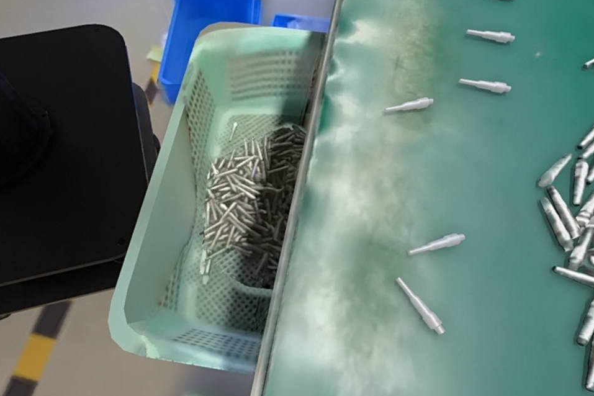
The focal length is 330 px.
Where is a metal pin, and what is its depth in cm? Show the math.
Position in the image: (569, 221)
Edges: (548, 186), (578, 237)
Size in pixels = √((578 − 548)² + (237 − 186)²) = 59 px
Physical size ≈ 2.6 cm
Distance = focal length × physical size ÷ size in pixels = 330 × 2.6 ÷ 59 = 14.5 cm
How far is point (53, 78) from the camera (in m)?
0.646
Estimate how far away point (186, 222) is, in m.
0.293
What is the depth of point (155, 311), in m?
0.249
